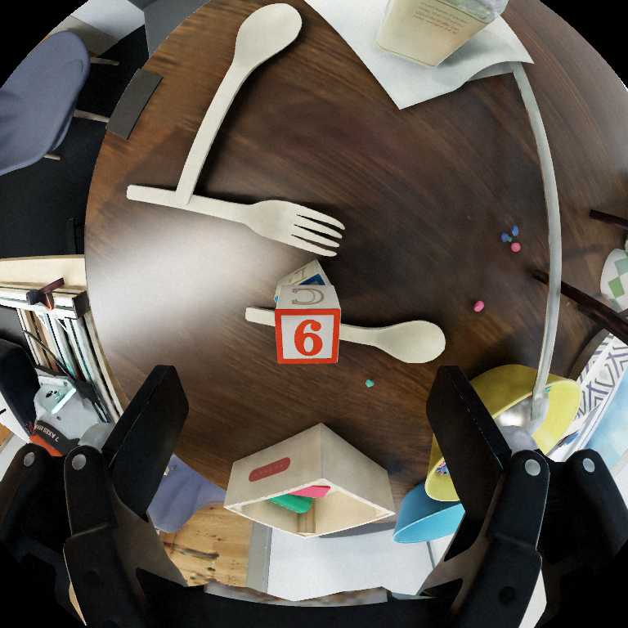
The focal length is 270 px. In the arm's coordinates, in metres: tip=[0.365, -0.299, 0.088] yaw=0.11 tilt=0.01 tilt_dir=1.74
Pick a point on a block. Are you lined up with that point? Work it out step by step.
Block: at (317, 329)
Spot straight below the gripper: (308, 328)
Error right in the picture: about 0.004 m
Error up in the picture: about 0.000 m
Picture right, in the arm's axes = (cos(yaw), sin(yaw)) = (cos(0.11), sin(0.11)) = (0.994, 0.110)
Picture up, in the arm's axes = (-sin(yaw), cos(yaw)) = (-0.110, 0.994)
Move = error right * picture right + error up * picture up = 0.004 * (0.994, 0.110) + 0.000 * (-0.110, 0.994) = (0.004, 0.000) m
Goal = tip + move = (0.365, -0.299) + (0.004, 0.000) = (0.369, -0.299) m
Length of the move = sqrt(0.004^2 + 0.000^2) = 0.004 m
Lined up (within 0.02 m)? 0.004 < 0.02, so yes
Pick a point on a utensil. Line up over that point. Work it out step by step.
Utensil: at (275, 20)
Spot straight below the gripper: (308, 328)
Error right in the picture: about -0.020 m
Error up in the picture: about 0.180 m
Picture right, in the arm's axes = (cos(yaw), sin(yaw)) = (cos(0.11), sin(0.11)) = (0.994, 0.110)
Picture up, in the arm's axes = (-sin(yaw), cos(yaw)) = (-0.110, 0.994)
Move = error right * picture right + error up * picture up = -0.020 * (0.994, 0.110) + 0.180 * (-0.110, 0.994) = (-0.040, 0.177) m
Goal = tip + move = (0.365, -0.299) + (-0.040, 0.177) = (0.325, -0.122) m
Length of the move = sqrt((-0.040)^2 + 0.177^2) = 0.181 m
Lined up already (within 0.02 m)? 0.181 >= 0.02, so no
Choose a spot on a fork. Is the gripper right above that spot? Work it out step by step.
Fork: at (280, 215)
Spot straight below the gripper: (308, 328)
Error right in the picture: about -0.017 m
Error up in the picture: about 0.044 m
Picture right, in the arm's axes = (cos(yaw), sin(yaw)) = (cos(0.11), sin(0.11)) = (0.994, 0.110)
Picture up, in the arm's axes = (-sin(yaw), cos(yaw)) = (-0.110, 0.994)
Move = error right * picture right + error up * picture up = -0.017 * (0.994, 0.110) + 0.044 * (-0.110, 0.994) = (-0.022, 0.042) m
Goal = tip + move = (0.365, -0.299) + (-0.022, 0.042) = (0.343, -0.257) m
Length of the move = sqrt((-0.022)^2 + 0.042^2) = 0.047 m
Lined up (within 0.02 m)? 0.047 >= 0.02, so no
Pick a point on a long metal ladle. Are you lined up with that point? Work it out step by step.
Long metal ladle: at (529, 408)
Spot straight below the gripper: (308, 328)
Error right in the picture: about 0.154 m
Error up in the picture: about -0.061 m
Picture right, in the arm's axes = (cos(yaw), sin(yaw)) = (cos(0.11), sin(0.11)) = (0.994, 0.110)
Picture up, in the arm's axes = (-sin(yaw), cos(yaw)) = (-0.110, 0.994)
Move = error right * picture right + error up * picture up = 0.154 * (0.994, 0.110) + (-0.061) * (-0.110, 0.994) = (0.160, -0.044) m
Goal = tip + move = (0.365, -0.299) + (0.160, -0.044) = (0.525, -0.343) m
Length of the move = sqrt(0.160^2 + (-0.044)^2) = 0.166 m
Lined up (within 0.02 m)? 0.166 >= 0.02, so no
